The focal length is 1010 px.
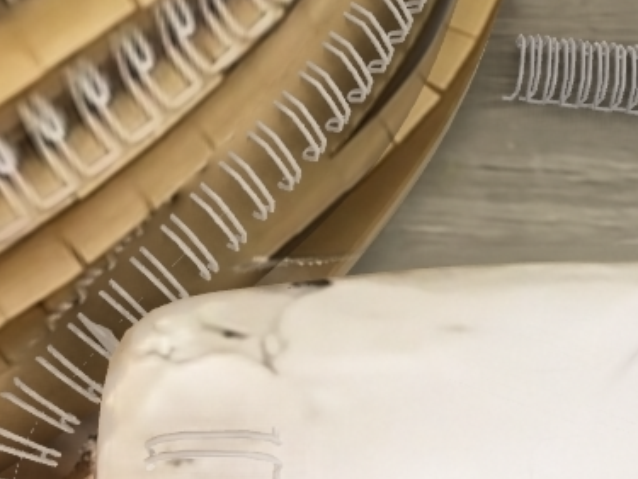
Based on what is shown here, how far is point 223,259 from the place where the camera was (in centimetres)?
21.0

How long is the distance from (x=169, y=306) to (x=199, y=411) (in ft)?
0.064

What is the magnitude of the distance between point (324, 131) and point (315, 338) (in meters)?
0.073

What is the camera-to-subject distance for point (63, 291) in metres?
0.184

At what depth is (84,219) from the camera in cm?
17.4

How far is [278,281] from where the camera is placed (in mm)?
227

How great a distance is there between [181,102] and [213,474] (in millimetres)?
62

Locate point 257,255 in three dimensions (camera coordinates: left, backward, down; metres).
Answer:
(0.013, -0.218, 0.004)

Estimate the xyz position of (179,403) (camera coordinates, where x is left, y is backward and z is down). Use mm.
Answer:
(21, -152, 25)

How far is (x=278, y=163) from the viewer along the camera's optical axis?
20.3cm

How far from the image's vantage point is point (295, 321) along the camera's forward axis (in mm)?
159

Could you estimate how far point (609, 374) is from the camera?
15.8cm

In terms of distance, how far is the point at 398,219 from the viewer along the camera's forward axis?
0.251m

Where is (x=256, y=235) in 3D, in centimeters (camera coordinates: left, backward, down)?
(1.3, -21.3, -0.1)

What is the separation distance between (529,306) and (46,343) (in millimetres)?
89

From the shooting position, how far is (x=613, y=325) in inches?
6.38
